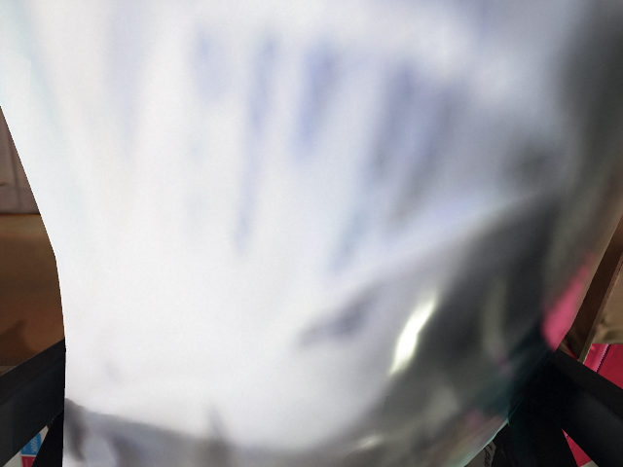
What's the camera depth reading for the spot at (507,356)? 6.2 cm.
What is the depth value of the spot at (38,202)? 6.4 cm.
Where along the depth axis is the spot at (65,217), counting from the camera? 6.1 cm.
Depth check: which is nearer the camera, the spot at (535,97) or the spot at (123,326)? The spot at (535,97).
